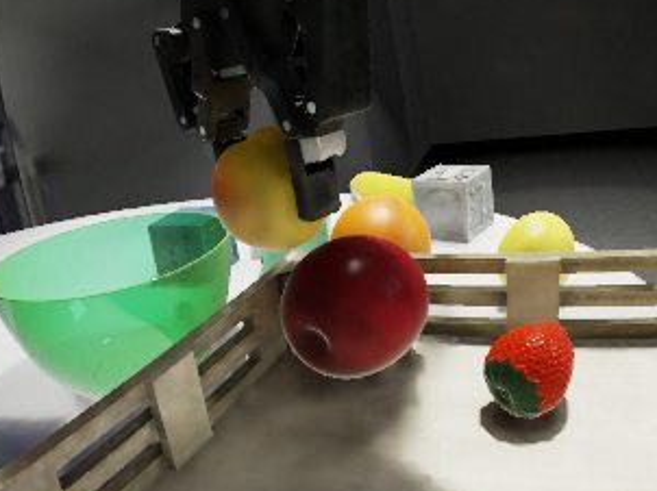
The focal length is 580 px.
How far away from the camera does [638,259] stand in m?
0.280

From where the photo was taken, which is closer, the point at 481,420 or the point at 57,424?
the point at 481,420

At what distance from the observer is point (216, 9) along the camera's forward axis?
24.6cm

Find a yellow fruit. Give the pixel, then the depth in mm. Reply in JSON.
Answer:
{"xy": [257, 190], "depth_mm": 248}

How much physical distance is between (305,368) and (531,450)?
0.140 meters

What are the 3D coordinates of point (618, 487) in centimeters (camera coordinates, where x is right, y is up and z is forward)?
(11.8, -9.7, 19.8)

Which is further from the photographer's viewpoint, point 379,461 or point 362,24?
point 379,461

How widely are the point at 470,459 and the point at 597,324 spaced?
0.120 metres

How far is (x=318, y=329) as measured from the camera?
279 mm

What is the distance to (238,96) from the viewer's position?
0.924ft

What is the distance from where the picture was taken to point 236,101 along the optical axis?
0.282 m

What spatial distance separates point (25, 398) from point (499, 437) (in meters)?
0.273

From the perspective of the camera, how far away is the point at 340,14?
0.668ft

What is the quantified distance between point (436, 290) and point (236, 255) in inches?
9.39

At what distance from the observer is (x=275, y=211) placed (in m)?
0.251

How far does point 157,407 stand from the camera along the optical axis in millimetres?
234

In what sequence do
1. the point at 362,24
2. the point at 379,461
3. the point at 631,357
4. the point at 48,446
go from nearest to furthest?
1. the point at 48,446
2. the point at 362,24
3. the point at 379,461
4. the point at 631,357

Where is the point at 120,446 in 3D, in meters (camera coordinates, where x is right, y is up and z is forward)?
(-0.082, -0.086, 0.219)
